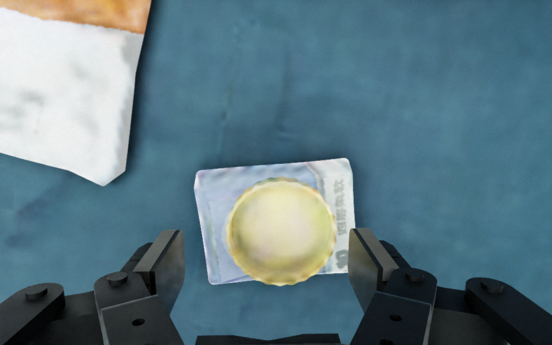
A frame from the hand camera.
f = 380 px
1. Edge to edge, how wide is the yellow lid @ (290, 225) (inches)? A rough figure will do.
2 inches
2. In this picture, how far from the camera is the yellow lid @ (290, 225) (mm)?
173 millimetres
